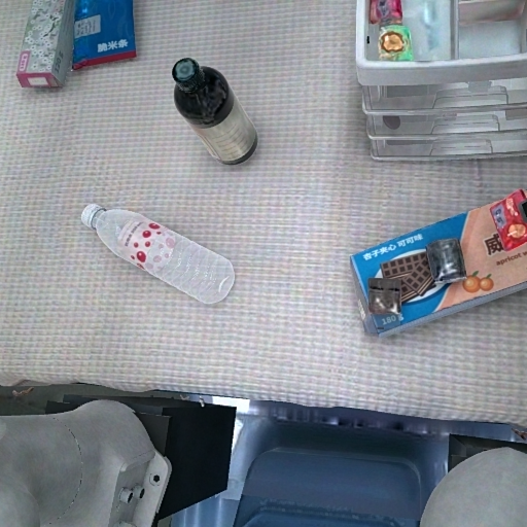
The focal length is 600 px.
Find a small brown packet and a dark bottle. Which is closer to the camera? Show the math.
Small brown packet: pixel (389, 308), depth ≈ 65.5 cm
Dark bottle: pixel (232, 143), depth ≈ 73.3 cm
Comparison: 65.5 < 73.3
Answer: small brown packet
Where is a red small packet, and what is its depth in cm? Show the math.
Location: (504, 217)
Edges: (505, 197), (522, 243)
Span in pixels = √((522 − 505)² + (243 − 197)²) = 49 px
Real span ≈ 4.7 cm
Depth = focal length × real span ÷ span in pixels = 600 × 4.7 ÷ 49 = 57.6 cm
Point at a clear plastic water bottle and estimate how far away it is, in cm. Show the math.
Location: (174, 262)
Edges: (93, 217), (230, 288)
Span in pixels = √((230 − 93)² + (288 − 217)²) = 154 px
Real span ≈ 20.2 cm
Depth = focal length × real span ÷ span in pixels = 600 × 20.2 ÷ 154 = 78.7 cm
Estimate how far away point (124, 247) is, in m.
0.747
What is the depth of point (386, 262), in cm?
67.7
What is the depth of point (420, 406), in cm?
67.6
